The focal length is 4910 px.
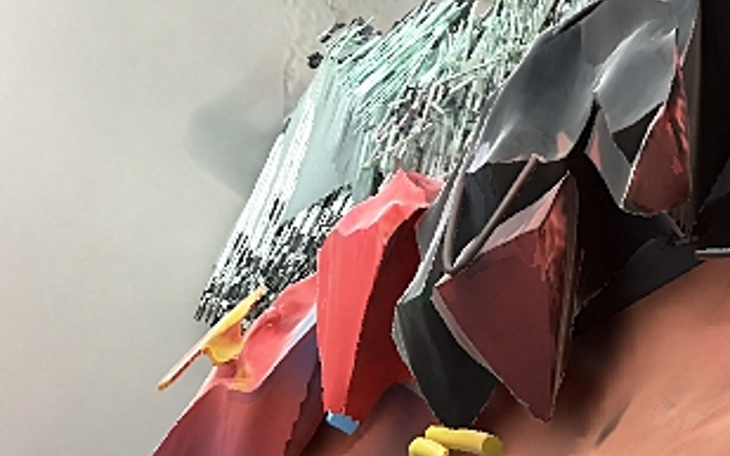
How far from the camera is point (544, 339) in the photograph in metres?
3.325

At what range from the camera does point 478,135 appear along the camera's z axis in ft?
11.635

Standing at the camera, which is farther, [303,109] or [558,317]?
[303,109]

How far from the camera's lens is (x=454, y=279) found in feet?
11.133

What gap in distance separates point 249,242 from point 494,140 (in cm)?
76.6

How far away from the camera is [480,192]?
3.409 meters

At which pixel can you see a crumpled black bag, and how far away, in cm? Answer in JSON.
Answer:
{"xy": [643, 138], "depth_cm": 329.9}

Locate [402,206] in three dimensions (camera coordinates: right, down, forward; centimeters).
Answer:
(2.7, -1.5, 355.5)

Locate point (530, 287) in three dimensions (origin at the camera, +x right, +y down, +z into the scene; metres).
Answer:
(0.113, 0.040, 3.338)

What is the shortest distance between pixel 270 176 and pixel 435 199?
2.219ft

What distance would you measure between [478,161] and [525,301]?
0.140 meters

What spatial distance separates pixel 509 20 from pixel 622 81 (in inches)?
26.59

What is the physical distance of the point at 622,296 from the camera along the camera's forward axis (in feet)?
11.317

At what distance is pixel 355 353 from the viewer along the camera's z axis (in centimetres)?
356.1

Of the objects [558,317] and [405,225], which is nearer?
[558,317]

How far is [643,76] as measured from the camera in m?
3.343

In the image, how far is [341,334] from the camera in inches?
140.51

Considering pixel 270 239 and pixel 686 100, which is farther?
pixel 270 239
